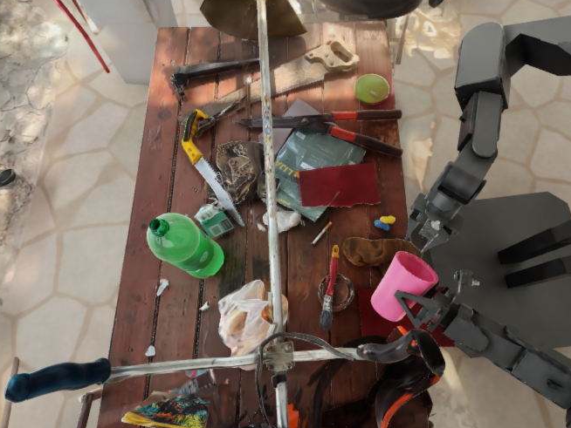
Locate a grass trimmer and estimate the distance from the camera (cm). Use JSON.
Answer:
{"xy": [233, 16], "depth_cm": 116.3}

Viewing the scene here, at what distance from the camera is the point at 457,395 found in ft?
4.978

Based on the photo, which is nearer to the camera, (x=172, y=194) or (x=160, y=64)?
(x=172, y=194)

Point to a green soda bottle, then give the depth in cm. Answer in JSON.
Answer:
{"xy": [182, 247], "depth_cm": 71.7}

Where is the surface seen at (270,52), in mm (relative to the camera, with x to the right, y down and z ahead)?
(-48, -524, 1197)

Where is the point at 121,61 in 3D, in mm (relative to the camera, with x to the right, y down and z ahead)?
(-877, -821, 2009)

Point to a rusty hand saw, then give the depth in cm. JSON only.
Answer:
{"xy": [302, 70], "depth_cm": 114.4}

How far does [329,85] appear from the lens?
1.141m

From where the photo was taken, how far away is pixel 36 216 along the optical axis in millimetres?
1922

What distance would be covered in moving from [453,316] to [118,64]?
6.783 ft

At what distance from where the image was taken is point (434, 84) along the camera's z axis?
2.052 metres

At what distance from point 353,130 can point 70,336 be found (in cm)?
155.7

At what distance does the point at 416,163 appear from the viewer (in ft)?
6.192

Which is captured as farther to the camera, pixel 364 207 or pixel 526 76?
pixel 526 76

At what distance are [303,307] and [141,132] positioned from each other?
1575 millimetres

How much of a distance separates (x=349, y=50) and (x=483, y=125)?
25.00 inches

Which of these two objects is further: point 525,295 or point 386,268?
point 525,295

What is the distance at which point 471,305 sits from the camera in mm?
1396

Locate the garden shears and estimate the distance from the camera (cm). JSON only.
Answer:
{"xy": [322, 128], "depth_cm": 105.7}

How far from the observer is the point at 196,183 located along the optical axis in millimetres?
1069

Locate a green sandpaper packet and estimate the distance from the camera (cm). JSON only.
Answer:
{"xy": [330, 148], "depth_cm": 105.8}

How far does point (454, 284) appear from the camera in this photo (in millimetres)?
1425
